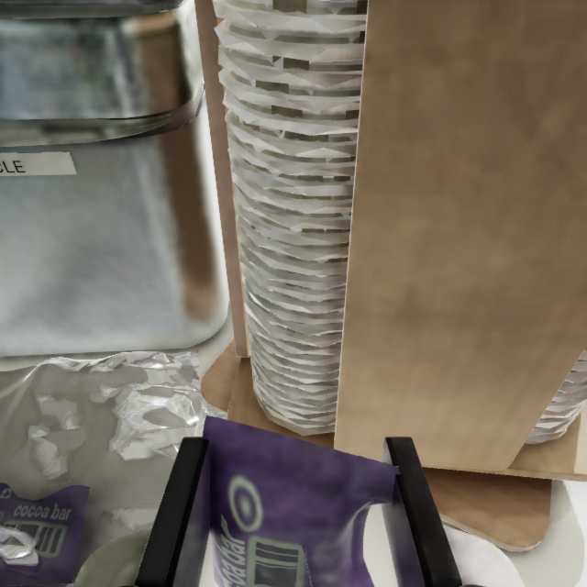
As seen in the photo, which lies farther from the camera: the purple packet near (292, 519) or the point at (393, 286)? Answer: Of the purple packet near (292, 519) and the point at (393, 286), the one farther from the camera is the point at (393, 286).
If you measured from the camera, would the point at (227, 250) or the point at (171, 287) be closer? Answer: Between the point at (227, 250) and the point at (171, 287), the one more in the foreground is the point at (227, 250).
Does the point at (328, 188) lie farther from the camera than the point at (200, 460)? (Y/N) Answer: Y
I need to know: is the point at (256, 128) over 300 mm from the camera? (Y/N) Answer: N
